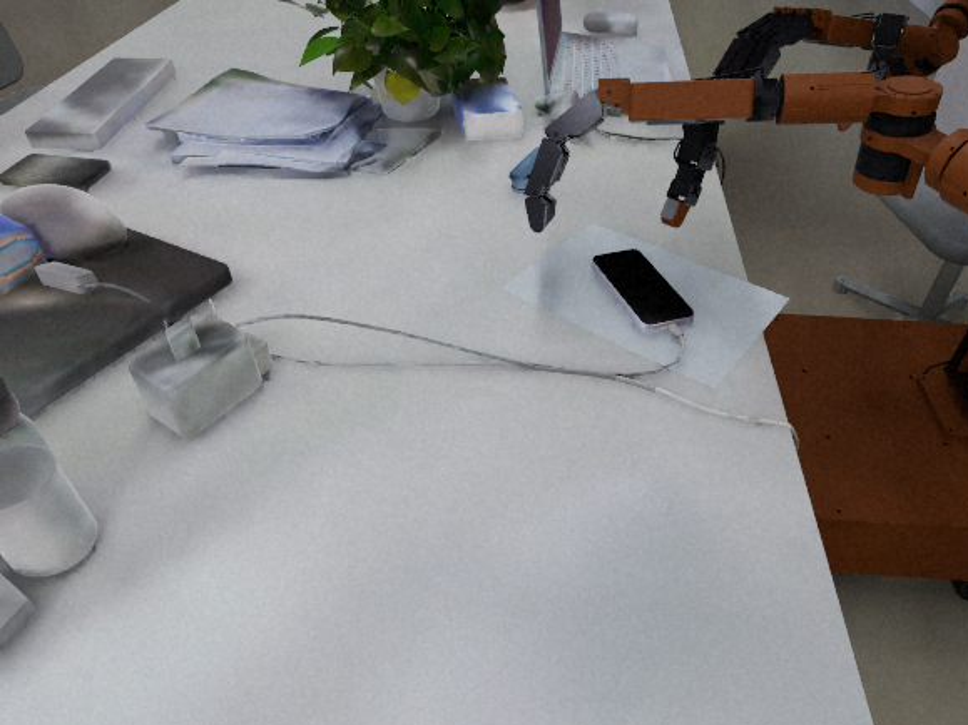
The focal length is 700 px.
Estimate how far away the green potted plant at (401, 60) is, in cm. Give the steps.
True size ≈ 33.0 cm
Edges: (300, 60), (504, 60)
Size in pixels = 504 - 300 = 204 px
Depth = focal length · true size / size in pixels = 700 · 33.0 / 204 = 113.2 cm
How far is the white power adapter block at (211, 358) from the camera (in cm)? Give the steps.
True size ≈ 11.8 cm
Edges: (147, 407), (247, 332)
Size in pixels = √((247 - 147)² + (407 - 332)²) = 125 px
Depth = focal length · true size / size in pixels = 700 · 11.8 / 125 = 66.1 cm
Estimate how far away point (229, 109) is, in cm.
117.6
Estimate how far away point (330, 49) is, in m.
1.132
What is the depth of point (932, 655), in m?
1.343
